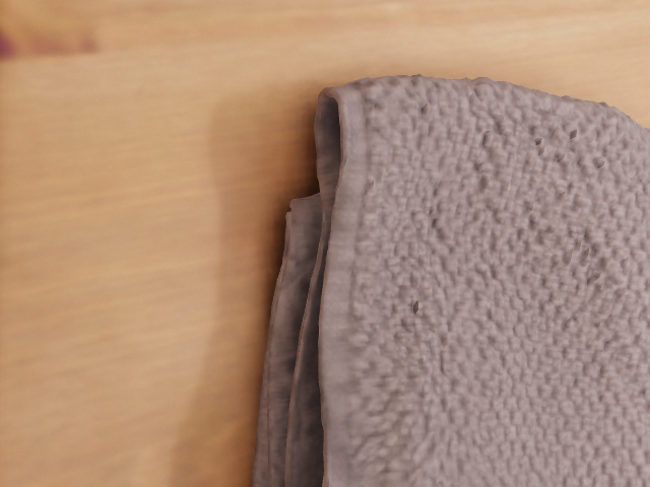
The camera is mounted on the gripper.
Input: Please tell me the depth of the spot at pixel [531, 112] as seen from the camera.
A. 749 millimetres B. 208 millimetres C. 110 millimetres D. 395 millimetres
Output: B. 208 millimetres
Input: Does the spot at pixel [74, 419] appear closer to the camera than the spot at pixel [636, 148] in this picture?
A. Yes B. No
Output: A. Yes
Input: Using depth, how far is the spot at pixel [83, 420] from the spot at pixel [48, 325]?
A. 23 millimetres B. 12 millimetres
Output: A. 23 millimetres
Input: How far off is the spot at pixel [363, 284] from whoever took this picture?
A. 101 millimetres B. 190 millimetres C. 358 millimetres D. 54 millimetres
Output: B. 190 millimetres
